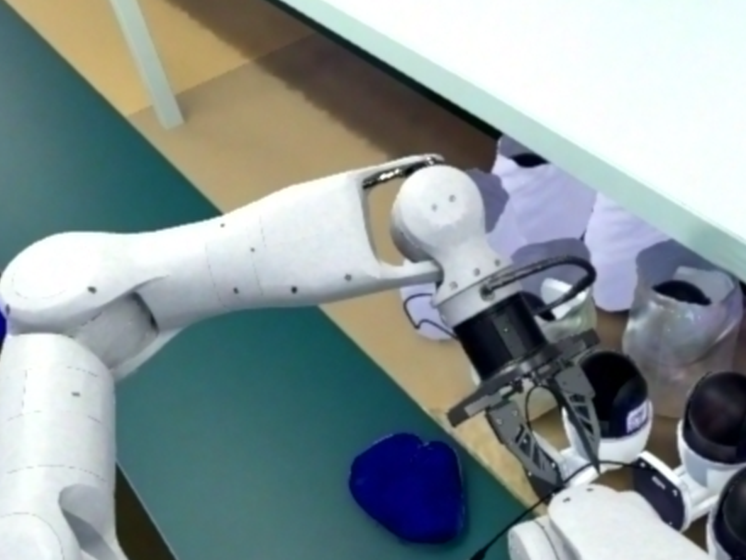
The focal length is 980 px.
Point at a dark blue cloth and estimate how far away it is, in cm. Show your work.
Pixel: (416, 472)
Endpoints: (349, 488), (462, 488)
Size in pixels = 462 - 349 = 113 px
True size ≈ 14.7 cm
Depth = focal length × true size / size in pixels = 980 × 14.7 / 113 = 127.5 cm
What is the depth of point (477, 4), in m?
1.14
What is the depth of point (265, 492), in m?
1.29
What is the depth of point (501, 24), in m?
1.09
